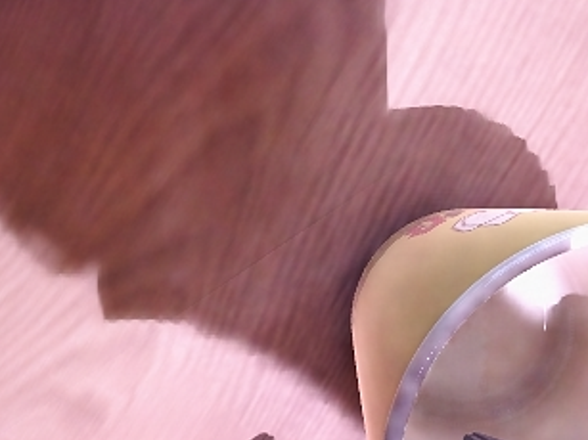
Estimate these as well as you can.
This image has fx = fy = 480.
The distance from the camera to the surface at (531, 35) is 14 cm.
Looking at the surface at (491, 289) and the surface at (294, 236), what sits nearer the lens is the surface at (491, 289).
The distance between the lens and the surface at (420, 159) is 15 cm.
The distance from the camera to the surface at (301, 266) is 15 cm.
The surface at (556, 272) lies at roughly 14 cm from the camera.
